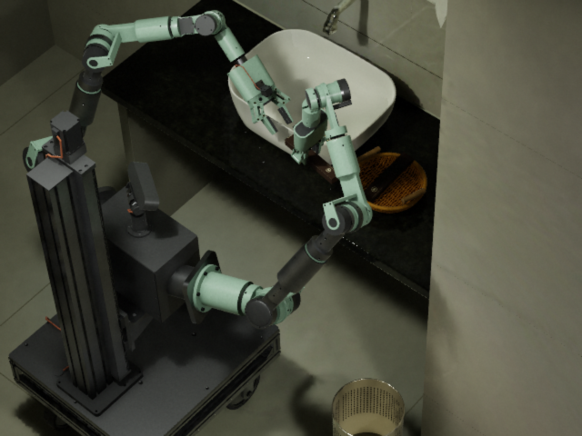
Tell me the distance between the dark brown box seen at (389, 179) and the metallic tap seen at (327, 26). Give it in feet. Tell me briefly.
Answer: approx 1.5 feet
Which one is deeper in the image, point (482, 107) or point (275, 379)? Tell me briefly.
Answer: Farther: point (275, 379)
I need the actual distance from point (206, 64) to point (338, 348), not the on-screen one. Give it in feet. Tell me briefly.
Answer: Just about 3.2 feet.
